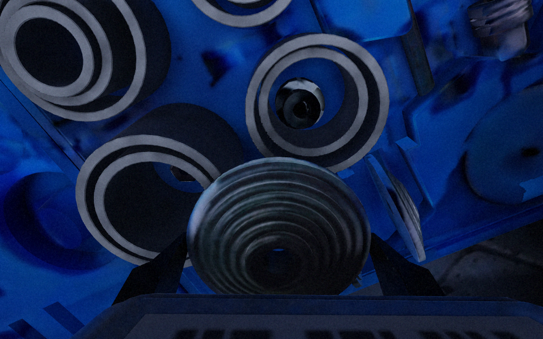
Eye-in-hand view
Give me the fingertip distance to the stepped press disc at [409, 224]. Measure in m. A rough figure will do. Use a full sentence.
From the fingertips, the distance to the stepped press disc at [409, 224] comes to 0.09 meters.
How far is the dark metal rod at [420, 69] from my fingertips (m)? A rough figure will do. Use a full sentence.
From the end effector fingertips to the dark metal rod at [420, 69] it is 0.14 meters.
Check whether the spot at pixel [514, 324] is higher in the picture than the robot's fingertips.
No.
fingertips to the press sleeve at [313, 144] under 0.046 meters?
No
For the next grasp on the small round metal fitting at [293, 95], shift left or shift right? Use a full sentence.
With respect to the fingers, the small round metal fitting at [293, 95] is located on the right.
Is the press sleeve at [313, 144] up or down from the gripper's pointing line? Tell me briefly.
It's up.
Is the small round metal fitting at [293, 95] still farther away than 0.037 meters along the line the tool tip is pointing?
Yes
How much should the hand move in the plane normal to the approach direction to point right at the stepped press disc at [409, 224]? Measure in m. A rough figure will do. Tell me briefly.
The gripper should go 0.08 meters right and 0.02 meters down.
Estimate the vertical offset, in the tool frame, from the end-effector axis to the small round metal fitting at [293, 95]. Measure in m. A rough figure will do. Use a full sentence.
In the eye-in-hand camera, the up/down gap between the gripper's aim and the small round metal fitting at [293, 95] is 0.05 meters up.
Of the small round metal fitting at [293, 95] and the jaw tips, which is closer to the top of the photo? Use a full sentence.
The small round metal fitting at [293, 95] is nearer the top of the photo than the jaw tips.
